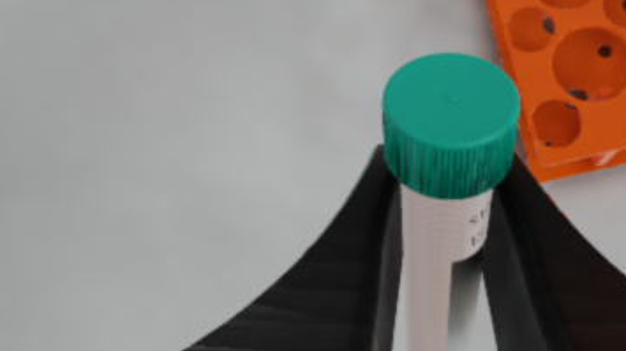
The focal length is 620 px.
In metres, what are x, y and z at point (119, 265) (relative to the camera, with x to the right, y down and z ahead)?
(-0.086, 0.040, 0.312)

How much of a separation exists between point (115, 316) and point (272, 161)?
98 millimetres

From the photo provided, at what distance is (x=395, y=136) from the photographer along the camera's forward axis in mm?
95

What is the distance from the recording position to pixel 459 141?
0.293 ft

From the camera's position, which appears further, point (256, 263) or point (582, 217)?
point (256, 263)

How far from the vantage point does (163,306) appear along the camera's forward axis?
30.3cm

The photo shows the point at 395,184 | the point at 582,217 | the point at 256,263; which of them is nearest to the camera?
the point at 395,184

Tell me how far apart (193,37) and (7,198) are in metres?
0.12

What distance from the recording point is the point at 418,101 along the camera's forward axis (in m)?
0.10

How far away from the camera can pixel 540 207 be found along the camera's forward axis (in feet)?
0.33

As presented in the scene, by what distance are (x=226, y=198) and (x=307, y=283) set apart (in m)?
0.22

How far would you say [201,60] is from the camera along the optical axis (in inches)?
12.46

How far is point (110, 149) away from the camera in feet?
1.06

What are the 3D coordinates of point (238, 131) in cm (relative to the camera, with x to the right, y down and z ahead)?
(-3.4, -2.2, 30.5)

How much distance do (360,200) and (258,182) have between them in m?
0.20

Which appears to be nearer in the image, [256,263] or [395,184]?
[395,184]

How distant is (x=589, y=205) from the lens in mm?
254

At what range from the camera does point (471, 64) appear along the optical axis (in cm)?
10.0

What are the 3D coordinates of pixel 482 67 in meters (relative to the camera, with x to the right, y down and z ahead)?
(0.028, -0.018, 0.099)

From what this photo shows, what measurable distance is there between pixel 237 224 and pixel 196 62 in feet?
0.27

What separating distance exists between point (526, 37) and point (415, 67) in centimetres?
18.6

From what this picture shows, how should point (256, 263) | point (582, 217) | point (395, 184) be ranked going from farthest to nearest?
point (256, 263)
point (582, 217)
point (395, 184)
